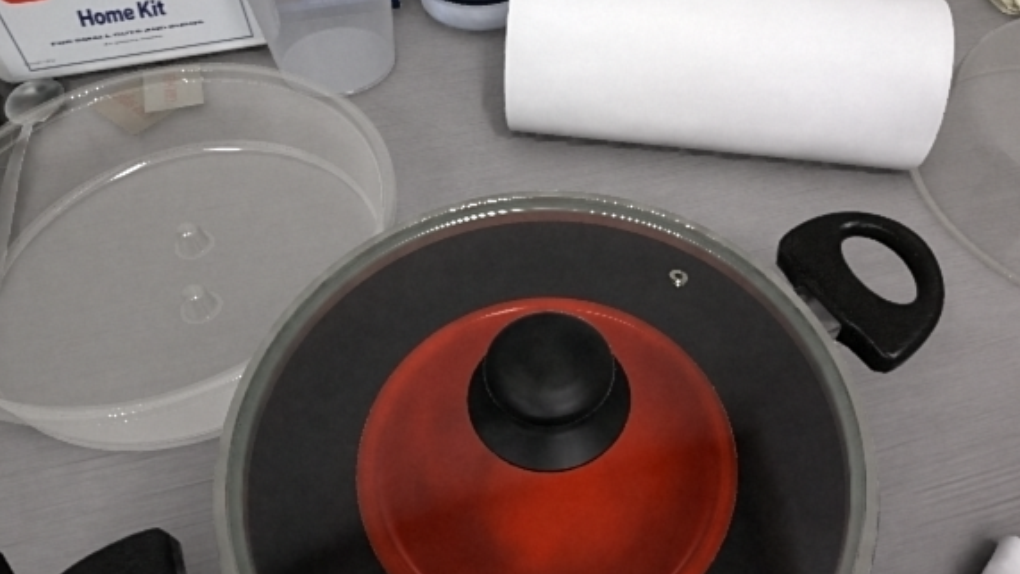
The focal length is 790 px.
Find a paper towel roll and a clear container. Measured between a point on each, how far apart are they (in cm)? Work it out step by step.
Paper towel roll: pixel (590, 52), depth ≈ 50.1 cm
Clear container: pixel (167, 254), depth ≈ 48.7 cm
Difference in the image plane ≈ 29.1 cm
Depth difference = 50.1 - 48.7 = 1.4 cm
Straight-line distance = sqrt(difference in the image plane^2 + depth difference^2) = sqrt(29.1^2 + 1.4^2) = 29.1 cm
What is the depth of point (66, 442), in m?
0.41
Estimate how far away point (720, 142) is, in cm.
53.0
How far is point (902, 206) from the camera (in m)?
0.53
